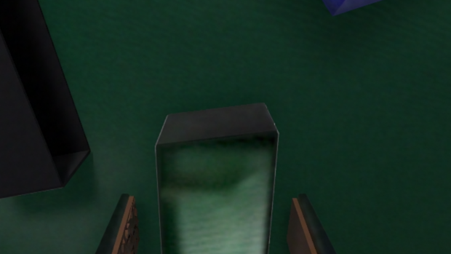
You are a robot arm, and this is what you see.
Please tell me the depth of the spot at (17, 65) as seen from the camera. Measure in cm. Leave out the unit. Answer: 16.2
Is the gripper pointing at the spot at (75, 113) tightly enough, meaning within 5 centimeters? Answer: no
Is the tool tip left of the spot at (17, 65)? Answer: no
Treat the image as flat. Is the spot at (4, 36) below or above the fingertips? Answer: above
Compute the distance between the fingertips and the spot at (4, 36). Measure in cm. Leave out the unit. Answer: 11.9
